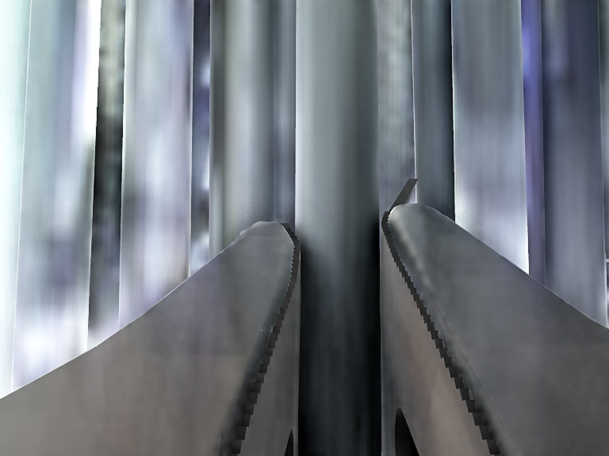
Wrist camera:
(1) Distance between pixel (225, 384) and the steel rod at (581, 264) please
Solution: Around 6.2 centimeters, point to point.
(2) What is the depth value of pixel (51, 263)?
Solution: That's 9.2 centimeters.
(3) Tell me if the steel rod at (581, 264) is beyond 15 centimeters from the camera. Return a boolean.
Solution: False
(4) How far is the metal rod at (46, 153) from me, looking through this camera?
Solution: About 9.3 centimeters from the camera.
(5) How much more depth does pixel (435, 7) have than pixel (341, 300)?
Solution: Around 2.5 centimeters deeper.
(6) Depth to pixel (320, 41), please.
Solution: 7.7 centimeters from the camera.
